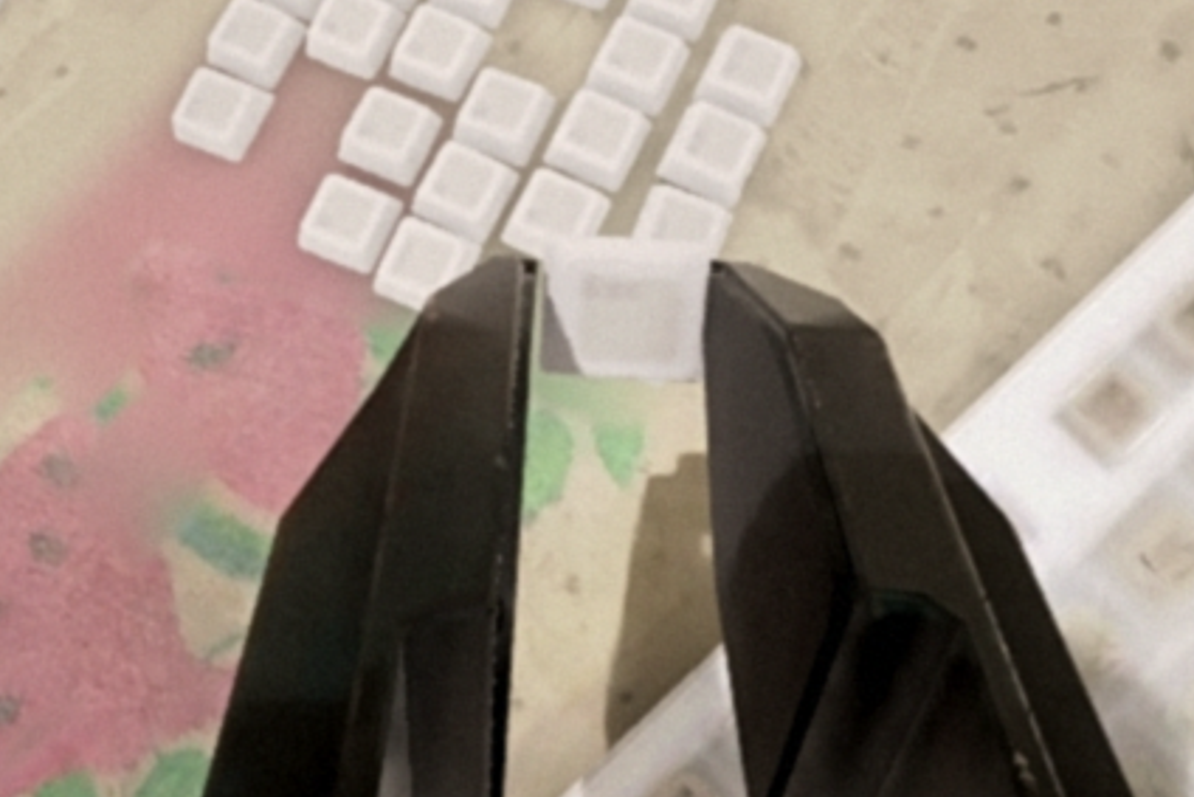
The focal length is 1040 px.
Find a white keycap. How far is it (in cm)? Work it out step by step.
Pixel: (615, 294)
Edge pixels: (540, 303), (703, 313)
Apparent span = √((703 - 540)² + (313 - 303)²) = 163 px
True span ≈ 1.7 cm
Distance from the camera = focal length · true span / apparent span = 1040 · 1.7 / 163 = 10.8 cm
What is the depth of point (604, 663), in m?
0.18
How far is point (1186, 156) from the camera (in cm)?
18.4
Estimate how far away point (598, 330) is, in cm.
10.5
